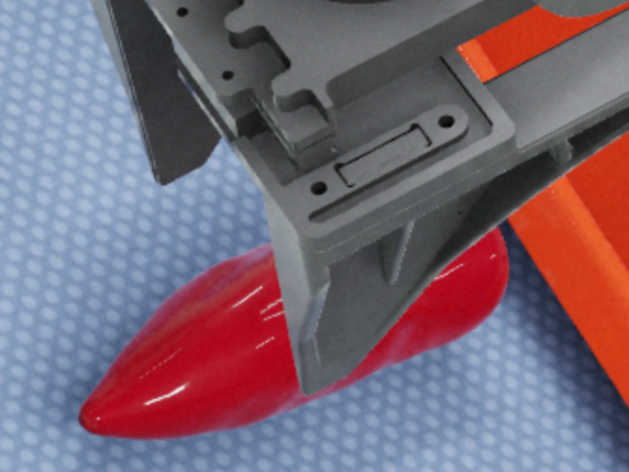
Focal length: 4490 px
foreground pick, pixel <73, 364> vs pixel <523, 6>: pixel <523, 6>
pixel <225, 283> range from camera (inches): 42
